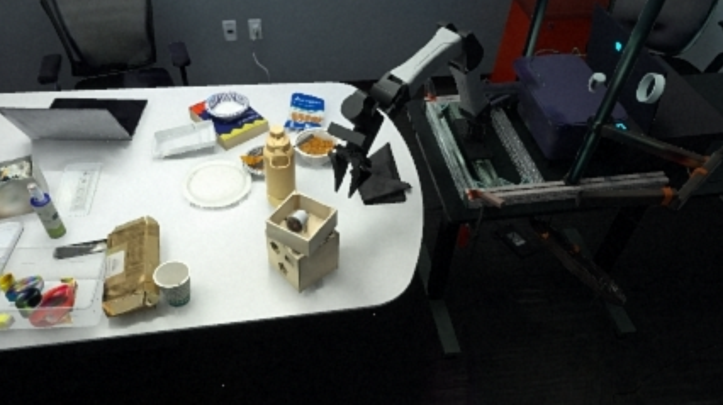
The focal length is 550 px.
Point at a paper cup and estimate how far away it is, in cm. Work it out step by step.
Pixel: (168, 271)
Endpoints: (171, 261), (171, 306)
Apparent size = 306 - 261 = 45 px
Physical size ≈ 11.6 cm
Distance = focal length * physical size / apparent size = 550 * 11.6 / 45 = 141.8 cm
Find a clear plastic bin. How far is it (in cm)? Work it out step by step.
Pixel: (82, 260)
Endpoints: (28, 247), (31, 328)
Apparent size = sqrt((31 - 28)^2 + (328 - 247)^2) = 81 px
Physical size ≈ 21.2 cm
Distance = focal length * physical size / apparent size = 550 * 21.2 / 81 = 144.0 cm
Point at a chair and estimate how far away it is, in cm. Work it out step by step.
Pixel: (111, 24)
Endpoints: (55, 28), (152, 7)
Apparent size = sqrt((152 - 55)^2 + (28 - 7)^2) = 99 px
Physical size ≈ 44.1 cm
Distance = focal length * physical size / apparent size = 550 * 44.1 / 99 = 245.0 cm
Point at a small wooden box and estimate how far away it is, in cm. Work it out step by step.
Pixel: (325, 214)
Endpoints: (276, 210), (327, 235)
Apparent size = sqrt((327 - 276)^2 + (235 - 210)^2) = 57 px
Physical size ≈ 14.5 cm
Distance = focal length * physical size / apparent size = 550 * 14.5 / 57 = 139.9 cm
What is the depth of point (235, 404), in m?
2.044
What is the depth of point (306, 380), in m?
2.110
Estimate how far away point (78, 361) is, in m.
2.159
